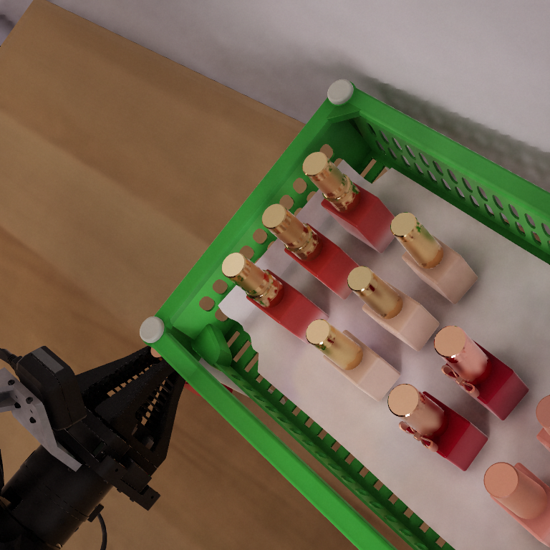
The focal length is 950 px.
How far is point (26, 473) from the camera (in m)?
0.63
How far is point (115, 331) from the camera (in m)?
0.81
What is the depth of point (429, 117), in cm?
57.6
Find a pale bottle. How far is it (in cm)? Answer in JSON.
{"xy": [374, 382], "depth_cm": 51.5}
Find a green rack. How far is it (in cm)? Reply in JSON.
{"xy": [185, 326], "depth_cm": 58.1}
